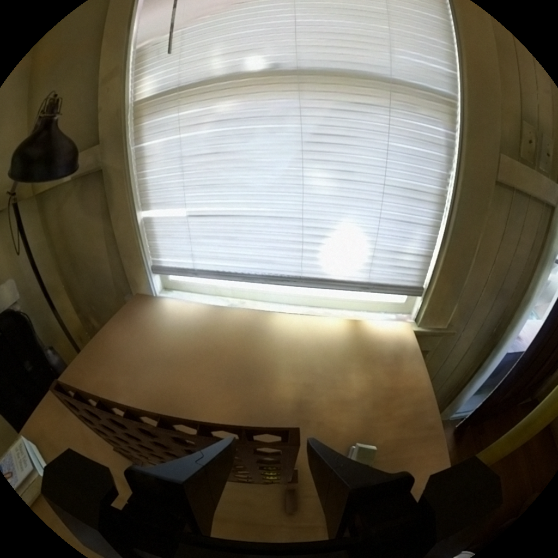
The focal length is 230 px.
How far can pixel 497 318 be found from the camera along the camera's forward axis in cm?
57.7

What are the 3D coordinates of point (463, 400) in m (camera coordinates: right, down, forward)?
(0.945, 0.624, 0.814)

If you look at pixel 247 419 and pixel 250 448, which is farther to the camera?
pixel 247 419

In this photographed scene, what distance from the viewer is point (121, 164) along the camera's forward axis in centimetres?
52.0

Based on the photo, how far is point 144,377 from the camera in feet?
1.427

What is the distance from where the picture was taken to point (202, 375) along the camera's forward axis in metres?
0.459

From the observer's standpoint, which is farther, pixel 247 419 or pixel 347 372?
pixel 347 372

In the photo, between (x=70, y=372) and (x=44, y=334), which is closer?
(x=70, y=372)

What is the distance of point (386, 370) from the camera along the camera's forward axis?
46.3 centimetres

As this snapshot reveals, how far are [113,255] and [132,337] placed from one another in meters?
0.379

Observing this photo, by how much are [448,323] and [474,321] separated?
0.133m

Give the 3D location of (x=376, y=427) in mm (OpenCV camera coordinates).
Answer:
(181, 277, 348)

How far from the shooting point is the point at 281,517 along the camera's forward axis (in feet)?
0.708

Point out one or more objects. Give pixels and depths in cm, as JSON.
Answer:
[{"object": "brown game board", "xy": [164, 440], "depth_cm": 15.2}]

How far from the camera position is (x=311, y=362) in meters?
0.497

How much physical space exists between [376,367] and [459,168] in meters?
0.521

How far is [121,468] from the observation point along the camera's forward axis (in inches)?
9.73

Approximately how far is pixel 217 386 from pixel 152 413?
312 mm
